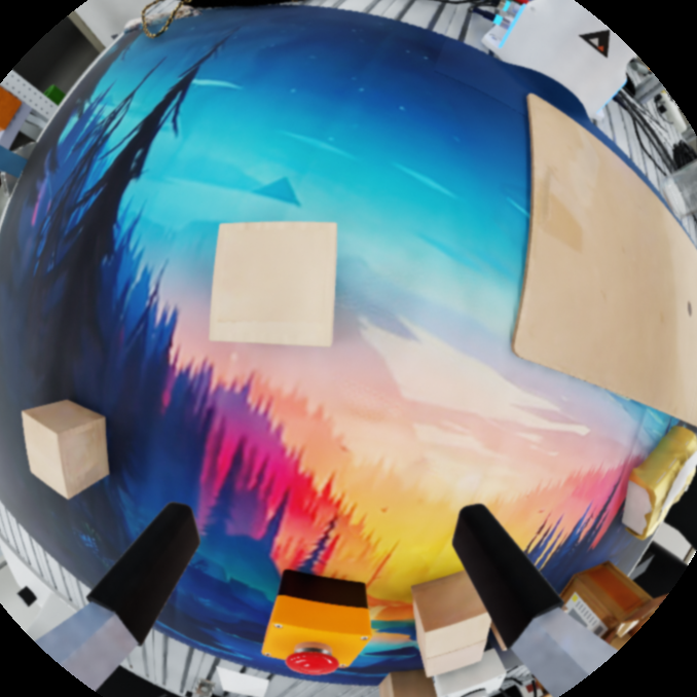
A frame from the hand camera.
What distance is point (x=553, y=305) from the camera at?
Close to 189 mm.
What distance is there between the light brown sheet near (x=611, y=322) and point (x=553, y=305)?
85 mm or so.
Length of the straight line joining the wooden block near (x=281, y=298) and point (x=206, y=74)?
Around 275 mm, point to point.
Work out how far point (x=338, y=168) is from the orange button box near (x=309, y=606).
Looks like 328 mm.
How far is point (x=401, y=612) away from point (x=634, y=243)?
455 mm
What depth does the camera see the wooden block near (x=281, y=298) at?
127 mm from the camera.
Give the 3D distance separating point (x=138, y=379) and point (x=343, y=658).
The distance is about 283 mm.
